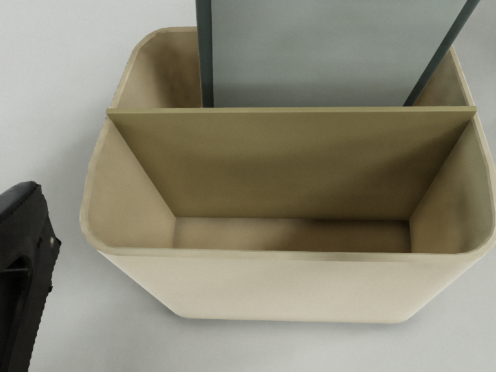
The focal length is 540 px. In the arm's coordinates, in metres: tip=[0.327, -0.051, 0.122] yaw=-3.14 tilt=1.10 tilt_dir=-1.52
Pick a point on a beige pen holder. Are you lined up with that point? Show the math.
Beige pen holder: pixel (305, 223)
Spot straight below the gripper: (295, 328)
Gap right in the picture: about 0.007 m
Gap up in the picture: about 0.049 m
Picture right, in the arm's axes = (cos(yaw), sin(yaw)) = (cos(-3.14), sin(-3.14)) = (-1.000, -0.002)
Picture up, in the arm's axes = (-sin(yaw), cos(yaw)) = (0.002, -1.000)
Move = gap right * picture right + gap up * picture up = 0.007 * (-1.000, -0.002) + 0.049 * (0.002, -1.000) = (-0.007, -0.049) m
Goal = tip + move = (0.327, -0.051) + (-0.007, -0.049) = (0.320, -0.100) m
Length of the move = sqrt((-0.007)^2 + (-0.049)^2) = 0.049 m
Lined up (within 0.02 m)? 0.049 >= 0.02, so no
